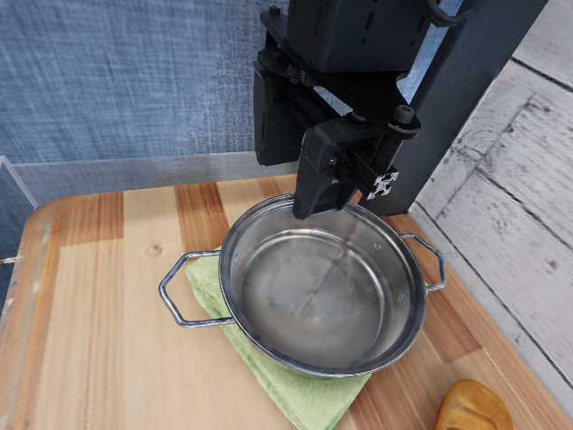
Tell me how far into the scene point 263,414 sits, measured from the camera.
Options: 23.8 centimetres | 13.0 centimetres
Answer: 13.0 centimetres
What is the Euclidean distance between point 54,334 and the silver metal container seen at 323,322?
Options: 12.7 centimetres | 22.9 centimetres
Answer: 12.7 centimetres
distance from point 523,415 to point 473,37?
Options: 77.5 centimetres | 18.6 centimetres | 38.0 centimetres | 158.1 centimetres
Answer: 18.6 centimetres
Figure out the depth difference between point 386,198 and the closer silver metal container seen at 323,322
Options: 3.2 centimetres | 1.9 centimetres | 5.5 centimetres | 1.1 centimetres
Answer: 5.5 centimetres
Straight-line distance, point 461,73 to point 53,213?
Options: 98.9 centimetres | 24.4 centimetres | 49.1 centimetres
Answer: 24.4 centimetres
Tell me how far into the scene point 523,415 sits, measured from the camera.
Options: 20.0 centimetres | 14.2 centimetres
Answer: 14.2 centimetres
